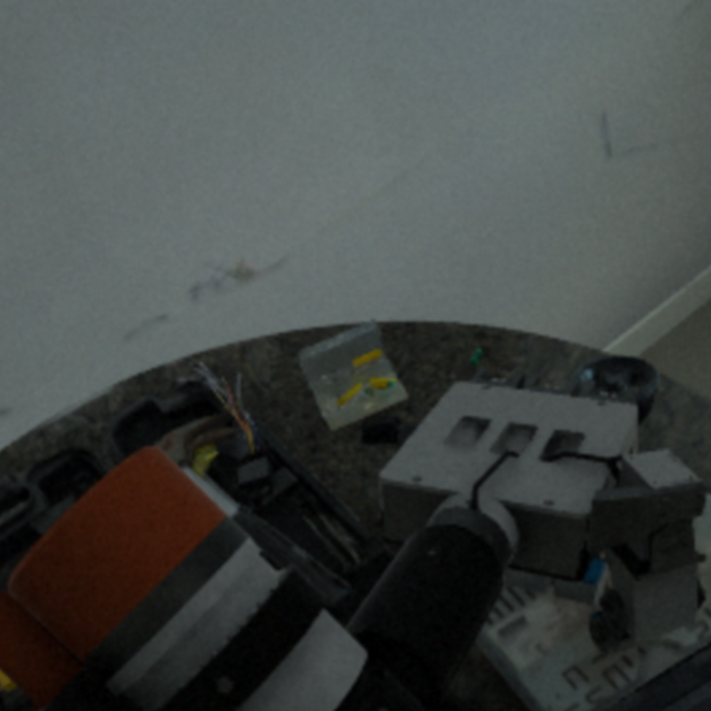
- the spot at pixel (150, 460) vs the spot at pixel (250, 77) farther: spot at pixel (250, 77)
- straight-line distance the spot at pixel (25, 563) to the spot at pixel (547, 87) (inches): 50.6
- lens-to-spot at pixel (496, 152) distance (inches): 55.9
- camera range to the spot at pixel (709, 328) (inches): 73.1
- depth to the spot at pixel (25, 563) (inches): 10.7
